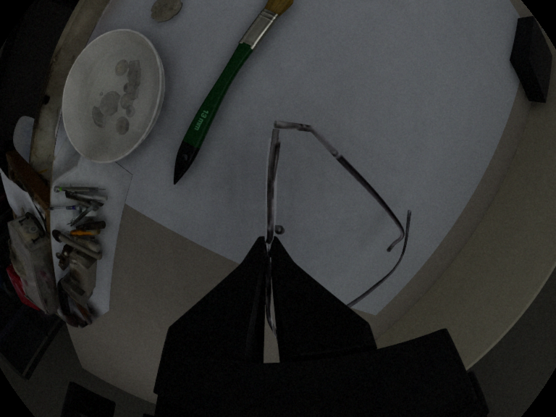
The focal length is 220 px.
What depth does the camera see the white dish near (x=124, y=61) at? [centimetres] around 11.4 centimetres
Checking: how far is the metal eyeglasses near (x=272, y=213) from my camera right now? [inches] around 3.3 inches
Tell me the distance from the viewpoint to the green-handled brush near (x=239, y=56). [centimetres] around 12.4 centimetres
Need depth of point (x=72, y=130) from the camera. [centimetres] around 12.0 centimetres
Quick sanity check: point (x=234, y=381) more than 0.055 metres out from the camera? no
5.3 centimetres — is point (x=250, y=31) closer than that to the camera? no
